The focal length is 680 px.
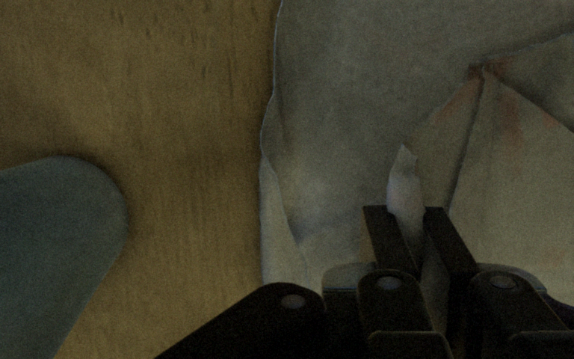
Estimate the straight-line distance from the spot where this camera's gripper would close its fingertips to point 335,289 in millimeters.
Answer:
42

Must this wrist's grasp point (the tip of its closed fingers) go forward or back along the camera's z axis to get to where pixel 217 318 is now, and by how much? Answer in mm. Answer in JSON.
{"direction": "back", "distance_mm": 57}

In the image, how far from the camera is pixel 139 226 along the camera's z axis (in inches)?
12.10

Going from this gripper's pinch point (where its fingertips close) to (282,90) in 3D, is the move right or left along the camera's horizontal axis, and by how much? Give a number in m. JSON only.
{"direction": "left", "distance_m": 0.030}

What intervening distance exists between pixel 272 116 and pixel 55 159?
96 mm

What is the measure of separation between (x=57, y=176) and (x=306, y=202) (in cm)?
10.1

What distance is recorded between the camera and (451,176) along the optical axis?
0.664ft

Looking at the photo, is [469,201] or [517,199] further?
[517,199]

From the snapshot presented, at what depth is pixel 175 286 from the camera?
0.313 metres

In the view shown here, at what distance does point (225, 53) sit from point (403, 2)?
2.88 inches

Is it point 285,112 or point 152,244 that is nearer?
point 285,112

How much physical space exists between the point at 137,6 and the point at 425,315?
20.5 cm

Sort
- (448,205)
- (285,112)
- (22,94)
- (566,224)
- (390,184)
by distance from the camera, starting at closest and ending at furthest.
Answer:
(390,184) → (448,205) → (566,224) → (285,112) → (22,94)

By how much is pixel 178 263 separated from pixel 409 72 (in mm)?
133

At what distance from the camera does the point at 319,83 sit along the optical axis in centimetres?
26.9

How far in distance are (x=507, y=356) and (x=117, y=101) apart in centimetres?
22.1

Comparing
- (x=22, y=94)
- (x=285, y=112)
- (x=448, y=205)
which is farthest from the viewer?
(x=22, y=94)

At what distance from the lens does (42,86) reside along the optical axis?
295mm

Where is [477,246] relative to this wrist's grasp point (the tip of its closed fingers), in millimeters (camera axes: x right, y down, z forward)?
(35, 7, 56)

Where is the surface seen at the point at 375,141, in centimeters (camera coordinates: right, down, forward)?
(3.5, -1.5, 27.3)

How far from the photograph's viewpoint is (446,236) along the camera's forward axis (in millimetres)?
150

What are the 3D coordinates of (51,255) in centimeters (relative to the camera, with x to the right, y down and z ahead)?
(-7.9, 2.5, 22.8)

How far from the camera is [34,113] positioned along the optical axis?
30.0 centimetres

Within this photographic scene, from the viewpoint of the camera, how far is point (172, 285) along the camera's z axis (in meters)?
0.313

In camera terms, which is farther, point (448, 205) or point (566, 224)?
point (566, 224)

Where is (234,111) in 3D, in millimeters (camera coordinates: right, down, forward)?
(-22, -28, 283)

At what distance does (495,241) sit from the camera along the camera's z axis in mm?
238
